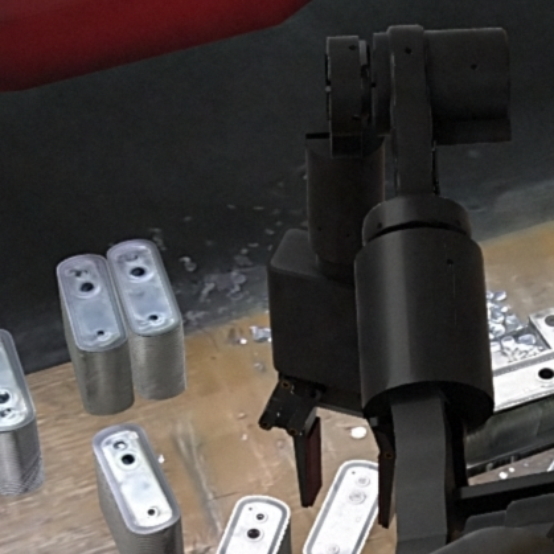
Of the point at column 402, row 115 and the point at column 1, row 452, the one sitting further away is the point at column 1, row 452.
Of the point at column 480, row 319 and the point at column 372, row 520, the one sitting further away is the point at column 372, row 520.
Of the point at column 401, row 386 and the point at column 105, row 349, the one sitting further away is the point at column 105, row 349.
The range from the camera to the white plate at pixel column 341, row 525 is 1.81 m.
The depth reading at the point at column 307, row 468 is 1.77 m.
